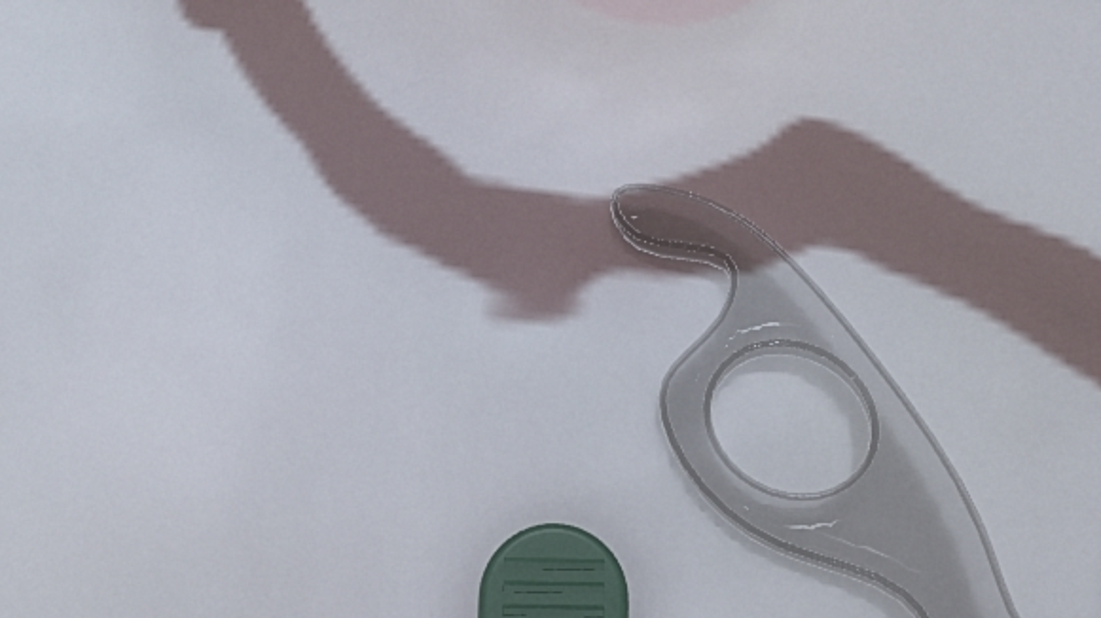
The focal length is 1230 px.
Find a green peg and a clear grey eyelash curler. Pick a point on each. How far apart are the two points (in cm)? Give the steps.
Green peg: pixel (578, 617), depth ≈ 8.7 cm
Clear grey eyelash curler: pixel (887, 545), depth ≈ 10.5 cm
Difference in the image plane ≈ 2.7 cm
Depth difference = 10.5 - 8.7 = 1.8 cm
Straight-line distance = sqrt(difference in the image plane^2 + depth difference^2) = sqrt(2.7^2 + 1.8^2) = 3.2 cm
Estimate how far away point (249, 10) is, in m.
0.138
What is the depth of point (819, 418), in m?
0.119
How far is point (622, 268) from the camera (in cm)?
12.5
